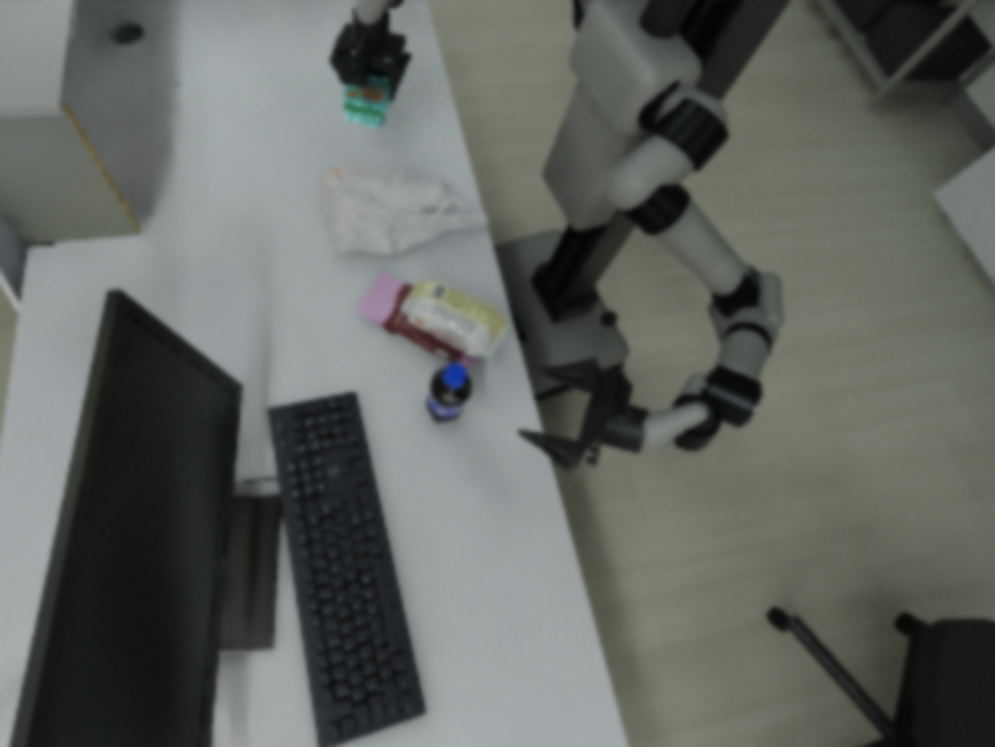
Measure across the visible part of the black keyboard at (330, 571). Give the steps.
Actual span ~ 13.3 cm
Edge pixels: (293, 579), (392, 560)
Span in the image = sqrt((392 - 293)**2 + (579 - 560)**2) = 101 px
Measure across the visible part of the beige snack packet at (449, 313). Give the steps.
Actual span ~ 16.6 cm
Edge pixels: (411, 292), (501, 342)
Span in the image = sqrt((501 - 411)**2 + (342 - 292)**2) = 103 px
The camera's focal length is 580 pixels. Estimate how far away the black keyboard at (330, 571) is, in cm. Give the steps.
Distance = focal length * actual span / span in the image = 580 * 13.3 / 101 = 76.4 cm
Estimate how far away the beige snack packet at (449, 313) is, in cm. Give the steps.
Distance = focal length * actual span / span in the image = 580 * 16.6 / 103 = 93.5 cm
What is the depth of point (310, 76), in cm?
123.0
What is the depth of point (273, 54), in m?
1.245
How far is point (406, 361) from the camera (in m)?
0.964
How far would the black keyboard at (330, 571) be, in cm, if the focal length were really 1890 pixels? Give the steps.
Distance = focal length * actual span / span in the image = 1890 * 13.3 / 101 = 248.9 cm
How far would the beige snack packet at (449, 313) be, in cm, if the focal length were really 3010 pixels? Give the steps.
Distance = focal length * actual span / span in the image = 3010 * 16.6 / 103 = 485.1 cm
